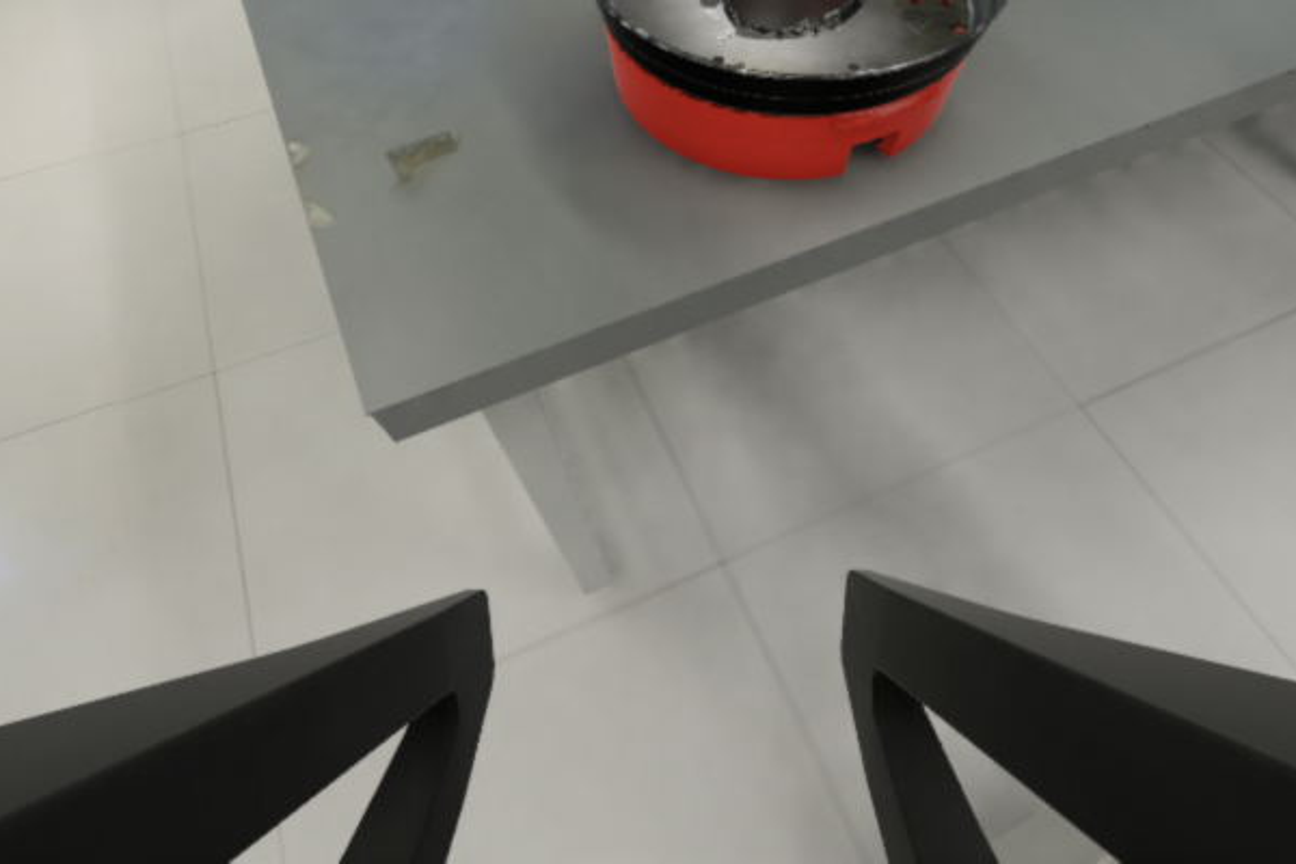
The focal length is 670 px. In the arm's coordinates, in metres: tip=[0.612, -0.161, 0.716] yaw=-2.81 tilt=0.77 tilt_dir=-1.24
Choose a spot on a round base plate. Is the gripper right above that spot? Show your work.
Round base plate: pixel (767, 102)
Going straight down, the gripper lands at: (683, 754)
Error right in the picture ≈ 0.045 m
Error up in the picture ≈ 0.281 m
Picture right, in the arm's axes = (cos(yaw), sin(yaw)) = (cos(-2.81), sin(-2.81)) = (-0.946, -0.326)
Picture up, in the arm's axes = (-sin(yaw), cos(yaw)) = (0.326, -0.946)
Move = error right * picture right + error up * picture up = 0.045 * (-0.946, -0.326) + 0.281 * (0.326, -0.946) = (0.049, -0.280) m
Goal = tip + move = (0.612, -0.161) + (0.049, -0.280) = (0.661, -0.441) m
Length of the move = sqrt(0.049^2 + (-0.280)^2) = 0.284 m
Lined up (within 0.02 m)? 0.284 >= 0.02, so no
